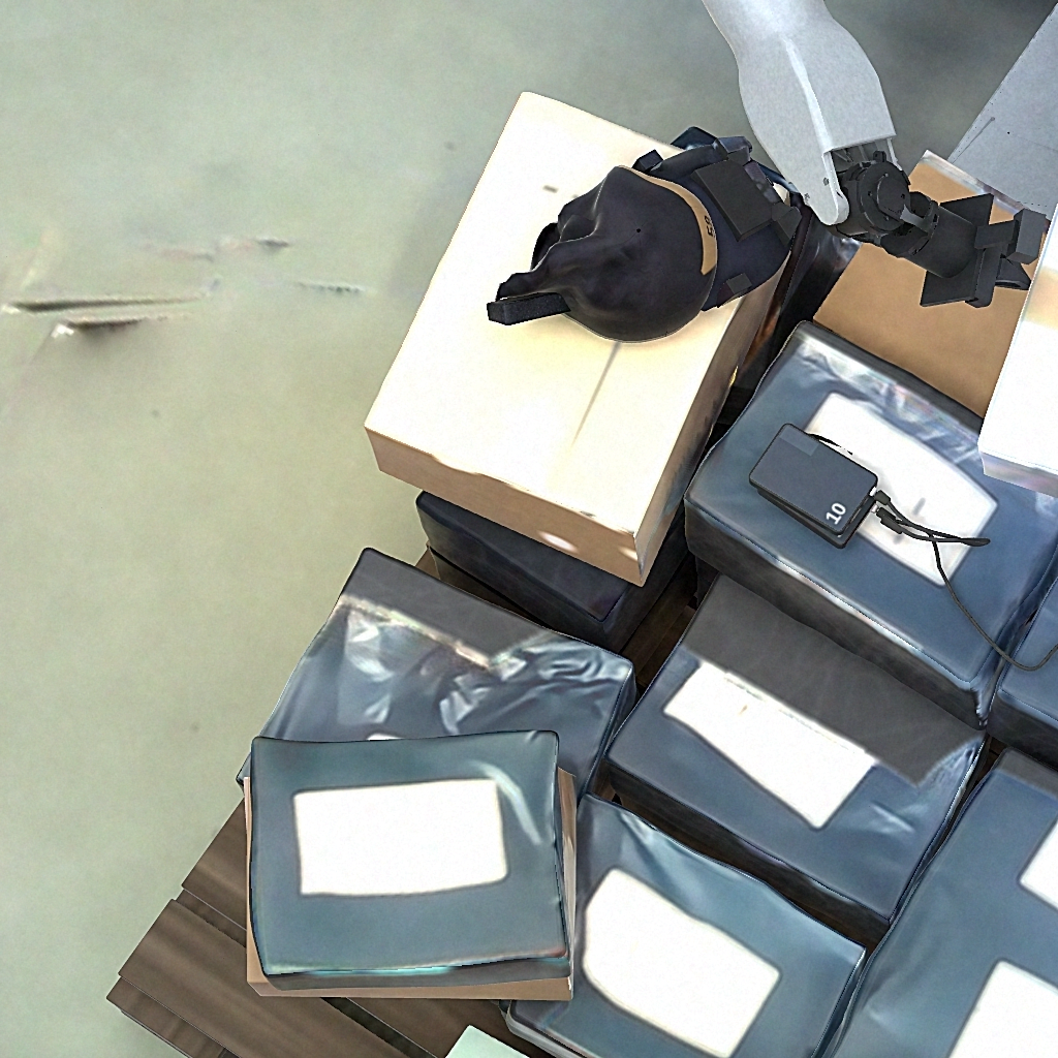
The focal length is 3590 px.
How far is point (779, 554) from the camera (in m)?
3.604
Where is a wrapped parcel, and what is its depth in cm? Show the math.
Location: (479, 879)
Edges: (249, 863), (562, 856)
Apparent span = √((562 - 249)² + (863 - 856)²) = 313 px
True span ≈ 31.0 cm
Depth = focal length × true span / apparent span = 3590 × 31.0 / 313 = 355.6 cm
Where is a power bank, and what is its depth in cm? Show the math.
Location: (821, 485)
Edges: (764, 450), (861, 508)
Apparent span = √((861 - 764)² + (508 - 450)²) = 113 px
True span ≈ 11.3 cm
Depth = focal length × true span / apparent span = 3590 × 11.3 / 113 = 359.0 cm
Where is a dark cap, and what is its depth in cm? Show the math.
Location: (719, 189)
Edges: (504, 325), (771, 181)
Apparent span = √((771 - 504)² + (325 - 181)²) = 303 px
True span ≈ 31.9 cm
Depth = focal length × true span / apparent span = 3590 × 31.9 / 303 = 378.0 cm
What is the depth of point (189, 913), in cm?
406.0
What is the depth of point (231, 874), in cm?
406.9
